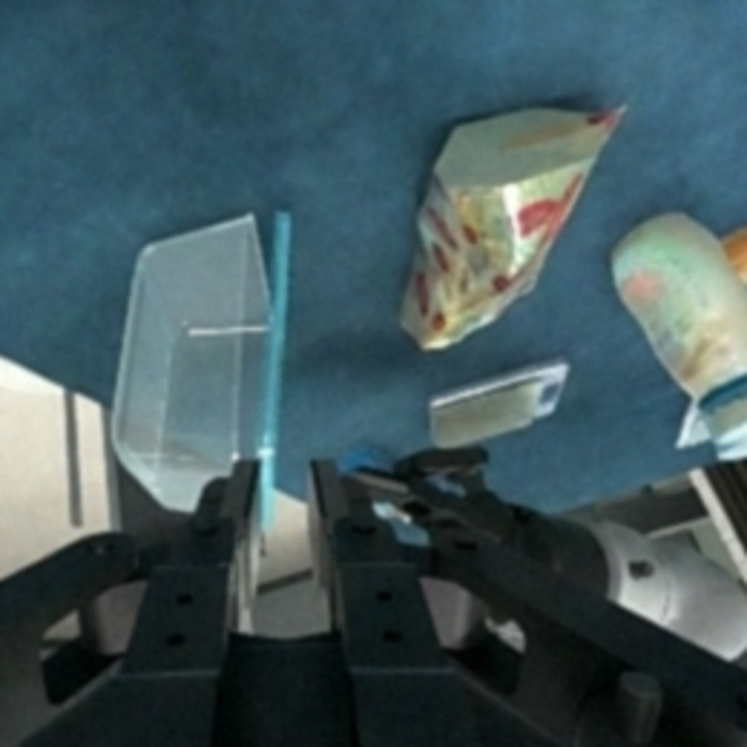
Where along the depth axis is the bottle near <728, 323>, counting from the camera?
=> 12.8 inches
camera to the digital scale distance pls
=> 21.7 inches
